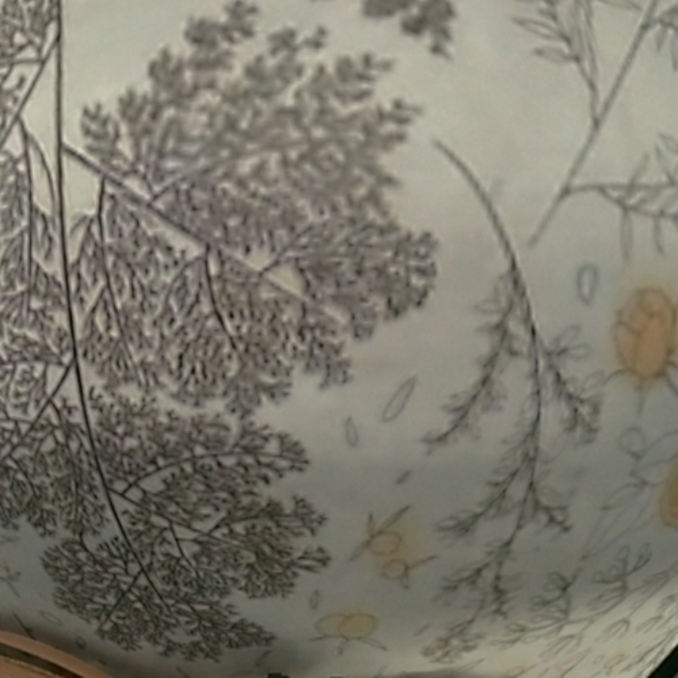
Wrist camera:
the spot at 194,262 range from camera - 64 mm
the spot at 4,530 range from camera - 78 mm
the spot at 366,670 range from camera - 105 mm
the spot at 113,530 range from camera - 80 mm
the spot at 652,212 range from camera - 68 mm
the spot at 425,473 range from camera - 81 mm
